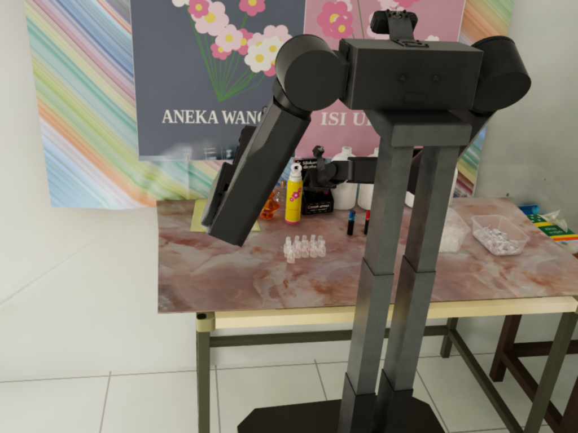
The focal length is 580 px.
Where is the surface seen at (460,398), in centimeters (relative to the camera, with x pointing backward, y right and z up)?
(-218.8, 65.1, -69.4)

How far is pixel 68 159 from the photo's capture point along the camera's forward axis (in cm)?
181.3

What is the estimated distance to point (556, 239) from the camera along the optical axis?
1.906 m

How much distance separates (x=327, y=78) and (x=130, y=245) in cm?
114.5

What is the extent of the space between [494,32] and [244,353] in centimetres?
146.9

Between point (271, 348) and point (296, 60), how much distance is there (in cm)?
147.0

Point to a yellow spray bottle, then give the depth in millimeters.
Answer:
(293, 196), 1777 millimeters

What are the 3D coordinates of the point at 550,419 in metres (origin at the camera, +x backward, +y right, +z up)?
(-1.919, 0.872, -0.679)

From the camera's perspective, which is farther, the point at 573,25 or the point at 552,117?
the point at 552,117

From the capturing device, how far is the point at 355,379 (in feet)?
4.369

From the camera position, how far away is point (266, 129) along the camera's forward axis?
3.730ft

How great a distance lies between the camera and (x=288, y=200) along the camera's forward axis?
179.2cm

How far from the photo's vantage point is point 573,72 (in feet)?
6.402

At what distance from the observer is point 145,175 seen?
187.6cm

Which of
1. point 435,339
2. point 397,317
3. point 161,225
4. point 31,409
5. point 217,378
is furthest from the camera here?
point 435,339

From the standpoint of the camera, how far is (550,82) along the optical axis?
1.954 metres

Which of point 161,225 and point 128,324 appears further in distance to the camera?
point 128,324

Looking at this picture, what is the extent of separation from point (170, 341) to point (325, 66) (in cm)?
144.3
